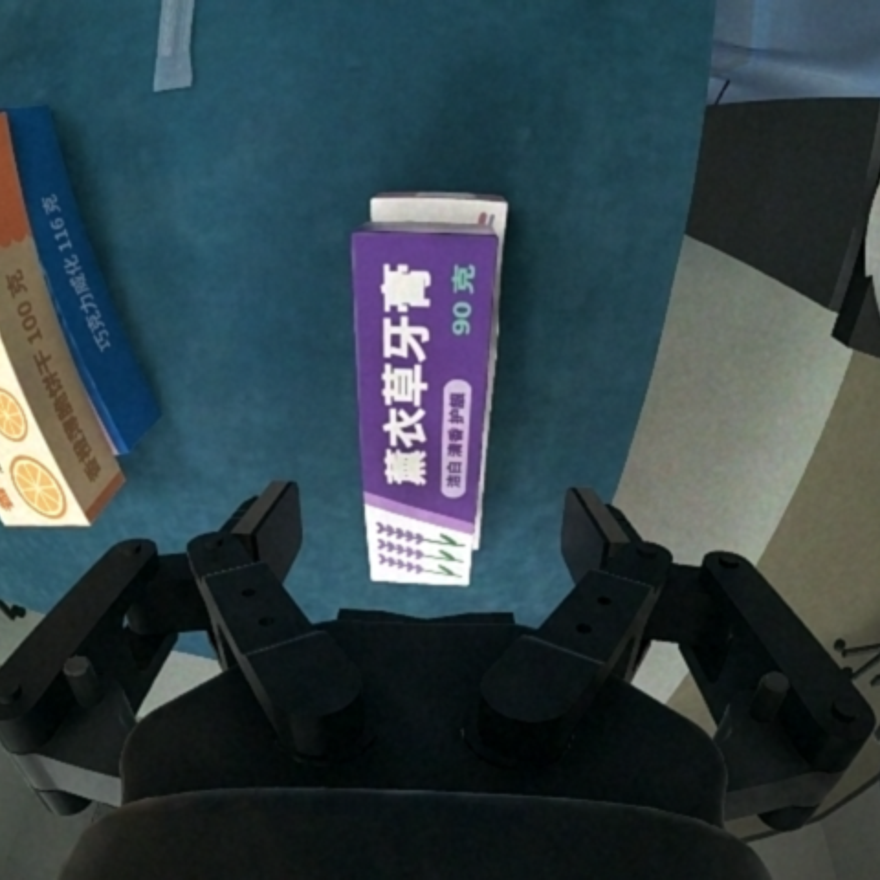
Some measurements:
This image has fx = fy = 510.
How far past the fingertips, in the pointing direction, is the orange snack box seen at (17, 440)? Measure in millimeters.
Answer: 58mm
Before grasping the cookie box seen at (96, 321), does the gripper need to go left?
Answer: Yep
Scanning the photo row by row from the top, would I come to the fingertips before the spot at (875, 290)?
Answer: Nope
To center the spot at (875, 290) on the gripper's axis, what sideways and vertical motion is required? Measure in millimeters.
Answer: 254mm to the right, then 84mm up
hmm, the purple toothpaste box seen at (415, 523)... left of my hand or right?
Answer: Left
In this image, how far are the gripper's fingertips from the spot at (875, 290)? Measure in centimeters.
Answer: 28cm
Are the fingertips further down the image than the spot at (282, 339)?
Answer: Yep
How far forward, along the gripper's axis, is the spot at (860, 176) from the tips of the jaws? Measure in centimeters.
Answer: 10cm
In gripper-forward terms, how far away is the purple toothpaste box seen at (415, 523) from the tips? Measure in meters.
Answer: 0.09m
